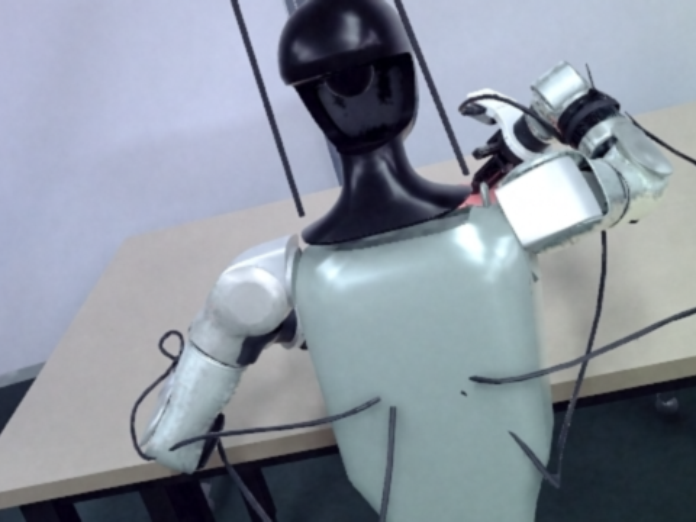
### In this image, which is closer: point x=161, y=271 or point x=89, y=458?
Point x=89, y=458.

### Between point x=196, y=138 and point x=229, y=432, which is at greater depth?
Point x=196, y=138.

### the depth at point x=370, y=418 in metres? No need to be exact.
0.9 m.

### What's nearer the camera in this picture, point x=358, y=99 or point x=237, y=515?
Point x=358, y=99.

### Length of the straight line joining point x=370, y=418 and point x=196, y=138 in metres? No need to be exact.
1.2 m.

